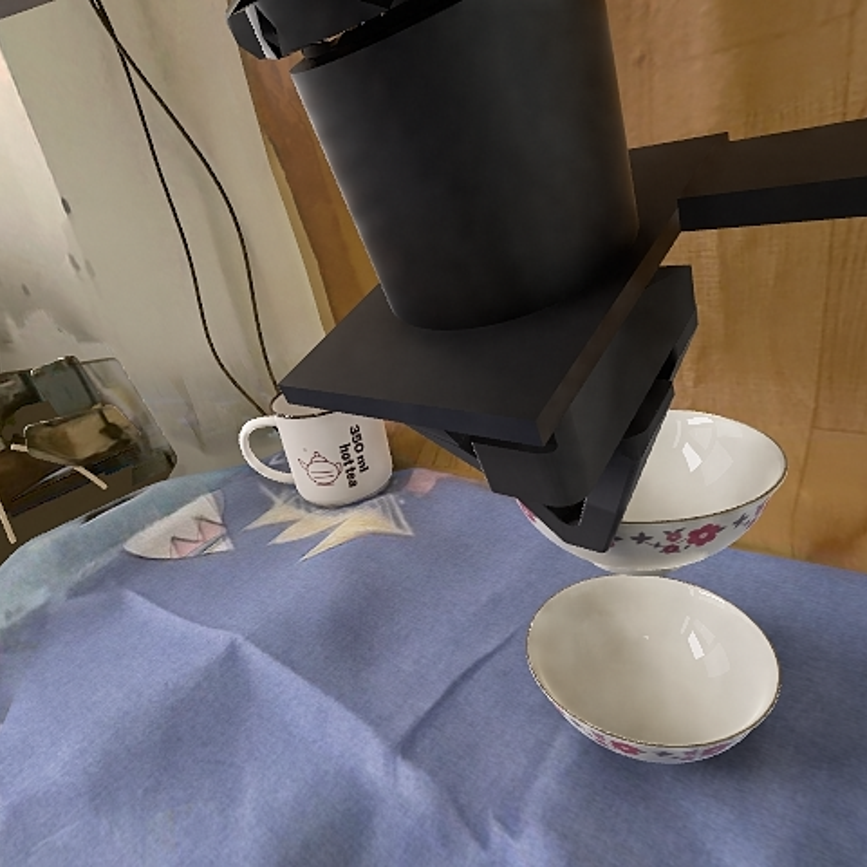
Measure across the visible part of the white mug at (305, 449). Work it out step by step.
Physical size ≈ 12.4 cm
Edges: (240, 432), (391, 472)
Apparent size = √((391 - 240)² + (472 - 432)²) = 156 px
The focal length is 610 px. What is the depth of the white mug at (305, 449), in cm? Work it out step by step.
Depth = focal length × physical size / apparent size = 610 × 12.4 / 156 = 48.5 cm
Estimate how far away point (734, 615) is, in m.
0.253
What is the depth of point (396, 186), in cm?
11.0
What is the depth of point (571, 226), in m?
0.111
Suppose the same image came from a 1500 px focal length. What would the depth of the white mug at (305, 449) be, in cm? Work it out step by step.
Depth = focal length × physical size / apparent size = 1500 × 12.4 / 156 = 119.2 cm
